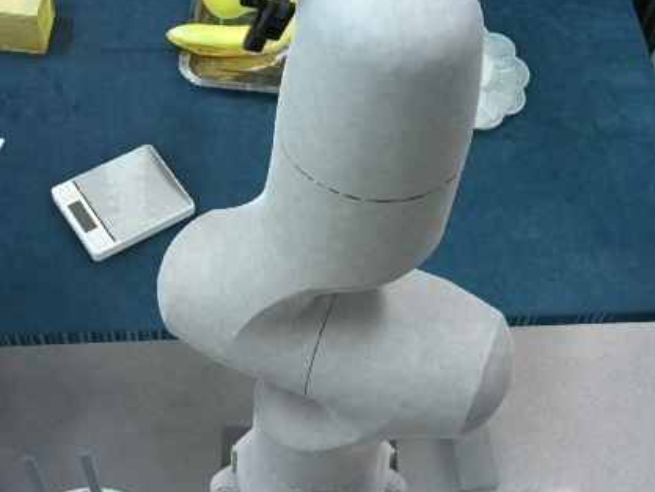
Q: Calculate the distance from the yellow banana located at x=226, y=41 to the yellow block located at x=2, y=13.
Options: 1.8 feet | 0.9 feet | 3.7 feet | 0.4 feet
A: 0.9 feet
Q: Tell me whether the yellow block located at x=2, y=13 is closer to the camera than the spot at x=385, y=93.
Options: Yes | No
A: No
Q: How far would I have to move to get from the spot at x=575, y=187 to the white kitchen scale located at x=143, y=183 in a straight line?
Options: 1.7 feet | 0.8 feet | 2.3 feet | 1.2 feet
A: 1.7 feet
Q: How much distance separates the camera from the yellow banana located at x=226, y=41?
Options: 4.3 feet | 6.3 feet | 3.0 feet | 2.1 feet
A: 4.3 feet
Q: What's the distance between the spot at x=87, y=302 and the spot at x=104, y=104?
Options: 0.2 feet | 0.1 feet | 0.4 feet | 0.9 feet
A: 0.9 feet
